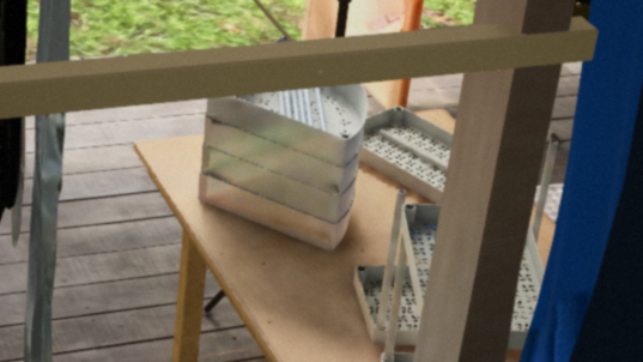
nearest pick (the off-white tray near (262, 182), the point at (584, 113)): the point at (584, 113)
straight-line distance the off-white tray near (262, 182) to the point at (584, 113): 1.09 meters
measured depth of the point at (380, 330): 2.42 meters
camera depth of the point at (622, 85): 1.59 meters
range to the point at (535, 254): 2.19 meters
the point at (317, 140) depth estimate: 2.57 meters
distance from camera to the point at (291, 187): 2.62 meters
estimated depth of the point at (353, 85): 2.74 meters
